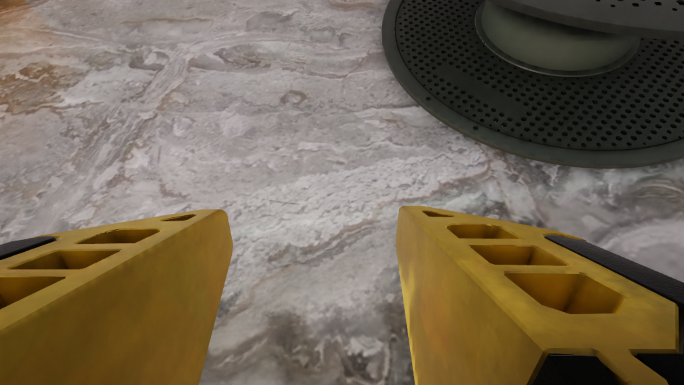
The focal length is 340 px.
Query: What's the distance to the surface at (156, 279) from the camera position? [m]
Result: 0.057
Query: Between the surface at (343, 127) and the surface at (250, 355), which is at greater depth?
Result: surface at (343, 127)
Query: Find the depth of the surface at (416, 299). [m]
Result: 0.072
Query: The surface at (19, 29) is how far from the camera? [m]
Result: 0.248
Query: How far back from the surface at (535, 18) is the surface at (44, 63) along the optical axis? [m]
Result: 0.059
